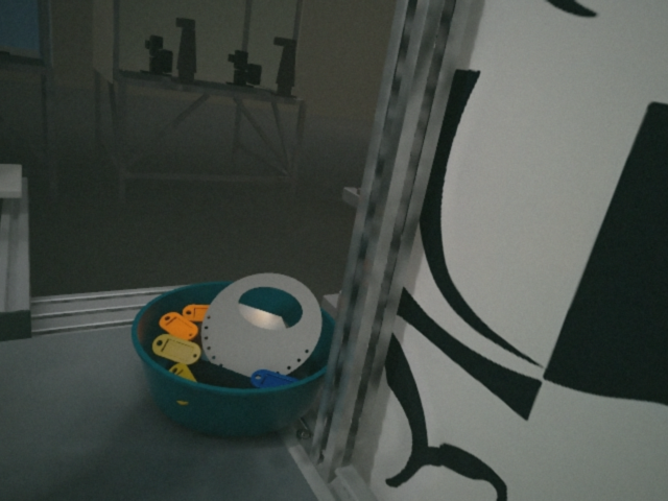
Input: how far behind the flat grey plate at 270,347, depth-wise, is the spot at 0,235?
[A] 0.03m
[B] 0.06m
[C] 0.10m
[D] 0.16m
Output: [D] 0.16m
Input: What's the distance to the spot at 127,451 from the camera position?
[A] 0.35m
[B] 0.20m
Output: [A] 0.35m
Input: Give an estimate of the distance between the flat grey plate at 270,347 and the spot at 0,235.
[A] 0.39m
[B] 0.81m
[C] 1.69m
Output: [A] 0.39m
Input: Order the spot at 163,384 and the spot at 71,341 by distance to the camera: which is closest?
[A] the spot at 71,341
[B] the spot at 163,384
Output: [B] the spot at 163,384
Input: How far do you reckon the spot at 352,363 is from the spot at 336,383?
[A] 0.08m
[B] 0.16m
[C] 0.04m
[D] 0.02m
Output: [C] 0.04m
